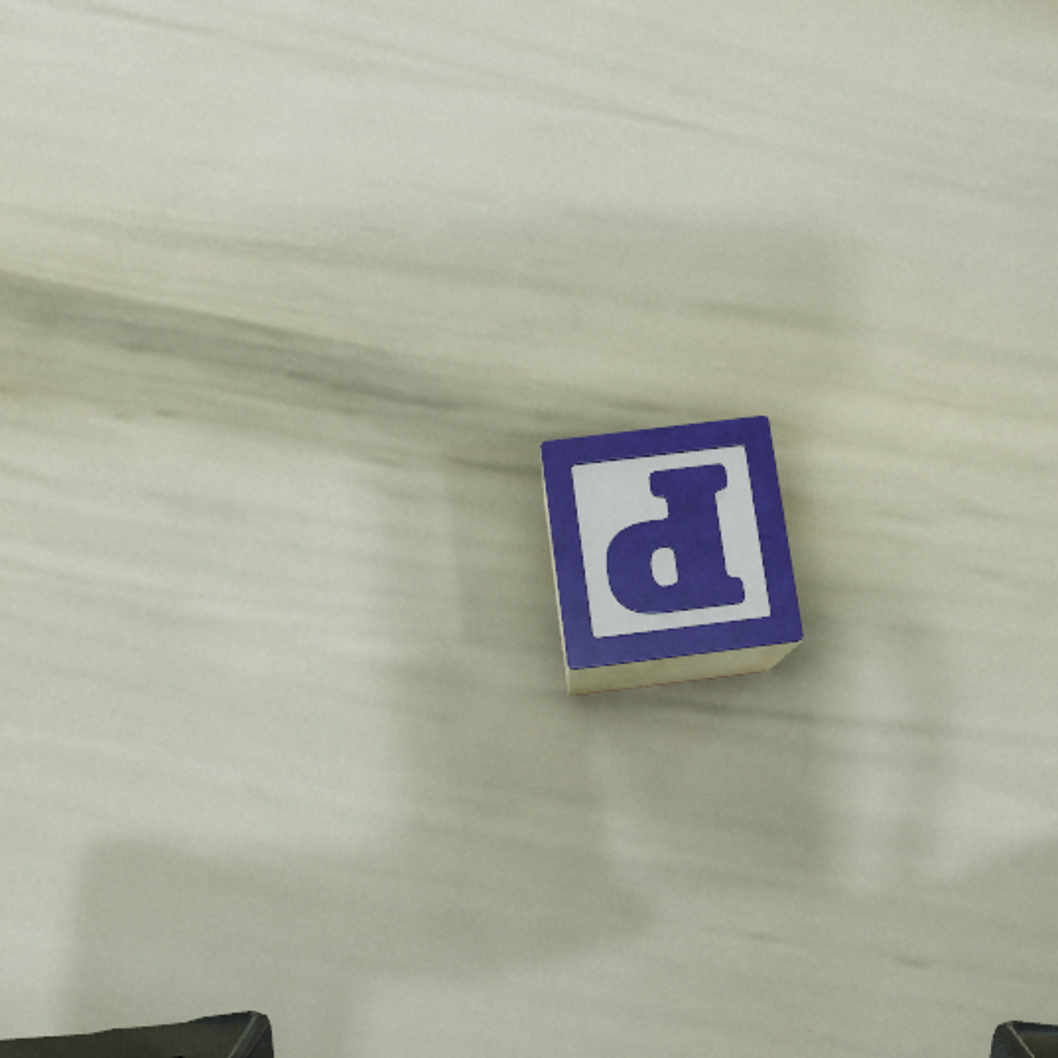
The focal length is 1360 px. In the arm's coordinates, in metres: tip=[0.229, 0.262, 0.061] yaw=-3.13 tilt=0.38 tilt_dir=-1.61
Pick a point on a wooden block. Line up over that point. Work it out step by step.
Wooden block: at (668, 513)
Spot straight below the gripper: (606, 937)
Gap right in the picture: about 0.007 m
Gap up in the picture: about 0.053 m
Picture right, in the arm's axes = (cos(yaw), sin(yaw)) = (cos(-3.13), sin(-3.13)) = (-1.000, -0.012)
Picture up, in the arm's axes = (-sin(yaw), cos(yaw)) = (0.012, -1.000)
Move = gap right * picture right + gap up * picture up = 0.007 * (-1.000, -0.012) + 0.053 * (0.012, -1.000) = (-0.006, -0.053) m
Target = tip + move = (0.229, 0.262) + (-0.006, -0.053) = (0.223, 0.209) m
Distance to move = sqrt((-0.006)^2 + (-0.053)^2) = 0.053 m
Lined up before moving (within 0.02 m)? 0.053 >= 0.02, so no
